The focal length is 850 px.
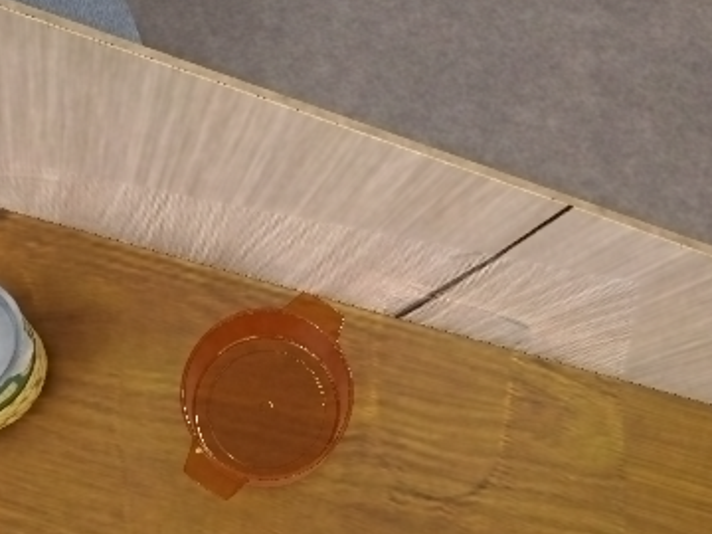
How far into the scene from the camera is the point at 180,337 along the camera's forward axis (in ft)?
1.531

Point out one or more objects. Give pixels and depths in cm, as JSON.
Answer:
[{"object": "reddish-brown pot", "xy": [287, 390], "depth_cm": 45.9}]

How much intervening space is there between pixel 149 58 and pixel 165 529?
0.241 metres

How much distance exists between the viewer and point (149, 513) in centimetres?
43.1

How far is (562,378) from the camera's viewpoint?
1.581ft

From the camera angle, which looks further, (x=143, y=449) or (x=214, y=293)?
(x=214, y=293)

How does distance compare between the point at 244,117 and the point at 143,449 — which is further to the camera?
the point at 143,449

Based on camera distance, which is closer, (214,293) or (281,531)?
(281,531)

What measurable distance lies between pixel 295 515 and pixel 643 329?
19.3 centimetres

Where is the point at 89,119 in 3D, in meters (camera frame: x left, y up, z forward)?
(0.116, 0.064, 0.360)

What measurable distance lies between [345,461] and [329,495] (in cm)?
1.9

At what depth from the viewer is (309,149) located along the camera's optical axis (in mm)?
339

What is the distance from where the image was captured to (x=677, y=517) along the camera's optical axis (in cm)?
46.1

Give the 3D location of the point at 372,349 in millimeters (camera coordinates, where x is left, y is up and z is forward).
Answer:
(-9, -45, 476)

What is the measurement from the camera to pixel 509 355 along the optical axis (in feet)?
1.587

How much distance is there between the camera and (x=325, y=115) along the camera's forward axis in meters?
0.319

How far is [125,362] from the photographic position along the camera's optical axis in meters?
0.458

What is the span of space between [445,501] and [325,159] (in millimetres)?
203
